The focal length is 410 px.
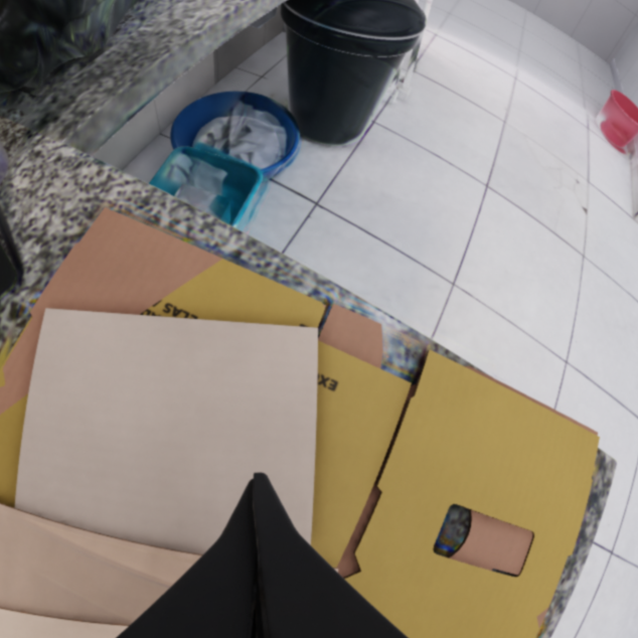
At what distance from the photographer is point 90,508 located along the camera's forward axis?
0.173 m

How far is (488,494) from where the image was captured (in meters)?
0.220

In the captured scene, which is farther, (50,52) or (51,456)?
(50,52)

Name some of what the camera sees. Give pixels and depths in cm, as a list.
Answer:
- crumpled black plastic bag (12, 14): 20.9 cm
- brown cardboard sheet (12, 567): 14.7 cm

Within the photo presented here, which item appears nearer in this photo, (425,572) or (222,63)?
(425,572)

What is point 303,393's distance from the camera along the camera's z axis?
21.7 centimetres

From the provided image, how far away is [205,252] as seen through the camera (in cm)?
24.3

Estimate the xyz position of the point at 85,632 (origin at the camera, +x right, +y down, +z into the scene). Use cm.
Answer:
(-11.1, 16.3, 14.3)

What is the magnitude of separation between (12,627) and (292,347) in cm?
22.8

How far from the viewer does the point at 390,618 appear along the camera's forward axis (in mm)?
185

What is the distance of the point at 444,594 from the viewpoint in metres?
0.195

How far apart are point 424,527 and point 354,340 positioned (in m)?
0.116

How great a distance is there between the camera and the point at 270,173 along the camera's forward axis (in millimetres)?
1107

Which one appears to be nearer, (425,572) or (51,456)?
(51,456)

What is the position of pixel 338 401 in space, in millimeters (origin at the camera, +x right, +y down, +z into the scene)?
(11, 45, 225)

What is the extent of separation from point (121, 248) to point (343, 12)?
0.880m

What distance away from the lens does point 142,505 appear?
0.180 m

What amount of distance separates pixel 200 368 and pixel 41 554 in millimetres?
137
